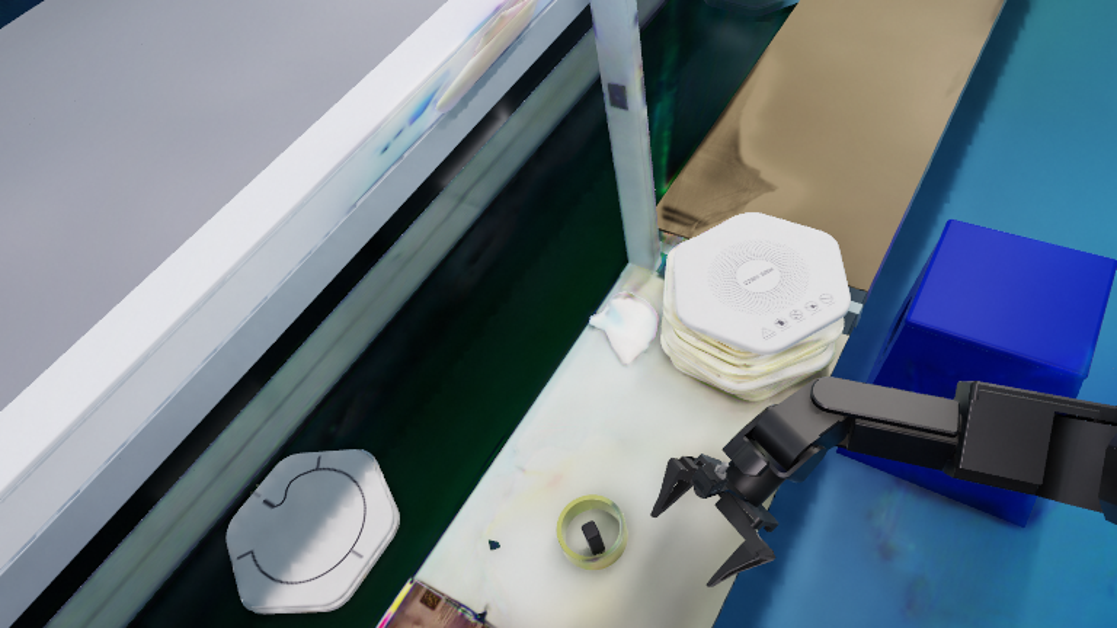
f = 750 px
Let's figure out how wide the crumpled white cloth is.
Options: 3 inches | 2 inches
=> 3 inches
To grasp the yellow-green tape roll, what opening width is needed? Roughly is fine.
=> 3 inches
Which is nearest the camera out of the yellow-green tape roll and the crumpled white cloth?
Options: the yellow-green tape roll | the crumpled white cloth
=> the yellow-green tape roll
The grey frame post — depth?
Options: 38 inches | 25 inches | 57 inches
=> 38 inches
